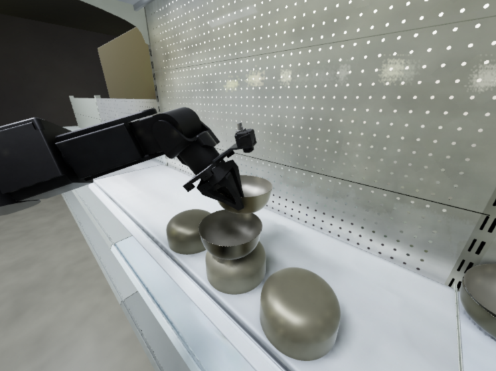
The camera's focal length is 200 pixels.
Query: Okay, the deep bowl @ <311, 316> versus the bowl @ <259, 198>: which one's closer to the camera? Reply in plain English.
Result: Between the deep bowl @ <311, 316> and the bowl @ <259, 198>, the one closer to the camera is the deep bowl.
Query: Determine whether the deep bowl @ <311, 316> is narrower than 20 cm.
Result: Yes
